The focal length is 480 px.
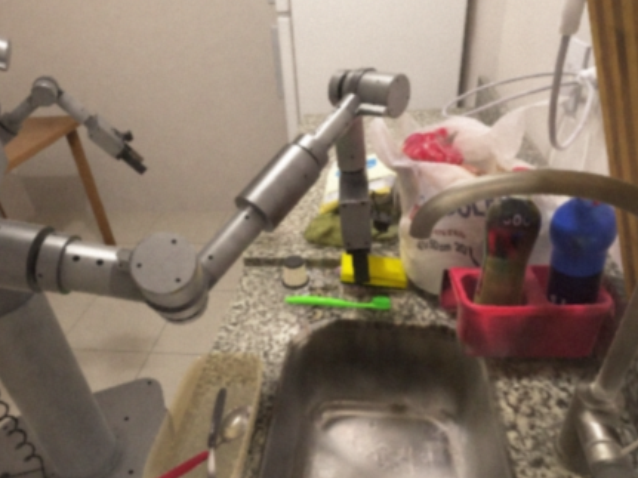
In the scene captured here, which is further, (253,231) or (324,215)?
(324,215)

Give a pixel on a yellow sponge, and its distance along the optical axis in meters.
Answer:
(393, 273), 0.834 meters

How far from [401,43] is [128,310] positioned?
1.68m

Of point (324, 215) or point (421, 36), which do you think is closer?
point (324, 215)

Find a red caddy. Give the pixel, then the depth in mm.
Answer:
(490,338), 664 mm

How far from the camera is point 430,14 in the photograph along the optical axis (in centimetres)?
171.4

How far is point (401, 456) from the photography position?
763mm

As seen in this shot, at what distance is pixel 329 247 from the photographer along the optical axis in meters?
0.93

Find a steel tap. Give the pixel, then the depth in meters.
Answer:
(586, 418), 0.491 meters

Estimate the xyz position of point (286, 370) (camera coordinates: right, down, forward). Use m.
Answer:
(-0.052, 0.203, 0.727)

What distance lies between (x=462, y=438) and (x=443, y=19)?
1.44 m

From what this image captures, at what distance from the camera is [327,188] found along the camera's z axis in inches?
38.62

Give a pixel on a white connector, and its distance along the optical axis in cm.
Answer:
[575,15], 42.6 cm

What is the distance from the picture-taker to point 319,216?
95.7 cm

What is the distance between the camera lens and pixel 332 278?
0.87m

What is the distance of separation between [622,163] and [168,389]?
1.74 metres

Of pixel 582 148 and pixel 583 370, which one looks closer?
pixel 583 370

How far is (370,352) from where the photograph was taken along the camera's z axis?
0.80m

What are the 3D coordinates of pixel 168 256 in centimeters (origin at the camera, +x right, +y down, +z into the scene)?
(-13.3, 1.6, 41.7)

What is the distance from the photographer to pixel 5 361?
95.7 centimetres

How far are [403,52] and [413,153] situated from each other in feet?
3.82
